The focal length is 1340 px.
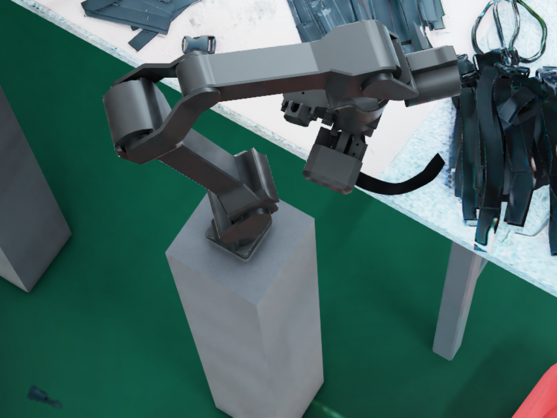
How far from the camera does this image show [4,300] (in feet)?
8.229

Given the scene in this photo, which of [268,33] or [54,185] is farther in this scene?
[54,185]

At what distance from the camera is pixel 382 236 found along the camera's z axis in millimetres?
2525

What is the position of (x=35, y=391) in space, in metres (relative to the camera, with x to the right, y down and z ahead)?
(-0.441, 0.331, 2.434)

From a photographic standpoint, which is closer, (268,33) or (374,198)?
(268,33)

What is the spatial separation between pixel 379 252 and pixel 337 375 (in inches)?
9.91

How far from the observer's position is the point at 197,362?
244.1cm

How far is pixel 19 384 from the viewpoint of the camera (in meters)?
2.441

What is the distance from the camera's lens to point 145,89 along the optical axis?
1384 mm

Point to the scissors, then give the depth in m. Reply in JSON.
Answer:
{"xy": [542, 23], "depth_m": 1.829}

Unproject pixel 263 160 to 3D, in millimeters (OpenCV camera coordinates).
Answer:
(-18, -58, 1614)

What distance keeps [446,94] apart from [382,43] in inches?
4.66

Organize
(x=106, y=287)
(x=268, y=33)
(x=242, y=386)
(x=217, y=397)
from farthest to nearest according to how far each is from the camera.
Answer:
(x=106, y=287) > (x=217, y=397) > (x=242, y=386) > (x=268, y=33)

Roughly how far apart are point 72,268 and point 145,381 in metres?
0.267

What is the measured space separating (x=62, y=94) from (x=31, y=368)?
57.0 centimetres

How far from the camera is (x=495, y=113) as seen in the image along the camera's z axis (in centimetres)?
174.6

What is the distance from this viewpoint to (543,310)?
2.451 metres

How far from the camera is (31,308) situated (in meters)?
2.499

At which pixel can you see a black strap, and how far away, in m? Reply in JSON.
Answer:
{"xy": [148, 20], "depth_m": 1.867}
